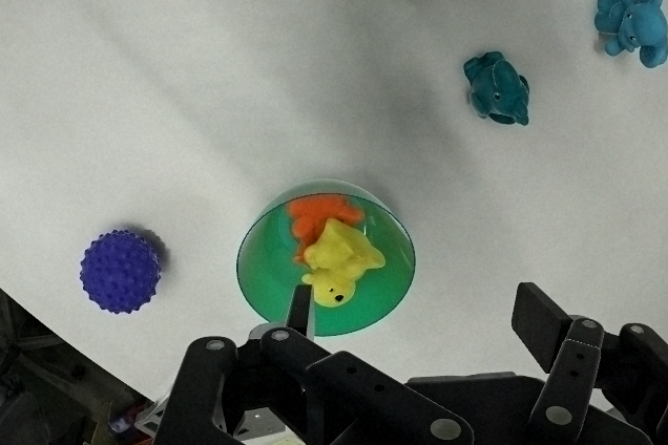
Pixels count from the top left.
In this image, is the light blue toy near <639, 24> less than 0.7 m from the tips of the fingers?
yep
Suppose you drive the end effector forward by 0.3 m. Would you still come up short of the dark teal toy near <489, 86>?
nope
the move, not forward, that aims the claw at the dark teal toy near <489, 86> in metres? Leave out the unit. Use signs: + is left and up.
[-0.09, 0.10]
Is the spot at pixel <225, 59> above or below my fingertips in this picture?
above
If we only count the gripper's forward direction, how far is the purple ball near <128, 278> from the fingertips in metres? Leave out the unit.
0.16
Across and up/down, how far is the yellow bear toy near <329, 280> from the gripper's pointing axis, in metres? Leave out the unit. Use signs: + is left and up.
[0.04, -0.07]
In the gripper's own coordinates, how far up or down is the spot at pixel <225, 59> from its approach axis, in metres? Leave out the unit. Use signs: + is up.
0.12
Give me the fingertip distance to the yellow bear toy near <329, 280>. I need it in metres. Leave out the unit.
0.20
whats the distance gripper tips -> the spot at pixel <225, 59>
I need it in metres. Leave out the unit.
0.26
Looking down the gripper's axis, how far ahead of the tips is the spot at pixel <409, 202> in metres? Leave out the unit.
0.24
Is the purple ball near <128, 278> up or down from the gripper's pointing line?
down
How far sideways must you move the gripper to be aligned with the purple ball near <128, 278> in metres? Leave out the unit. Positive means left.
0.22
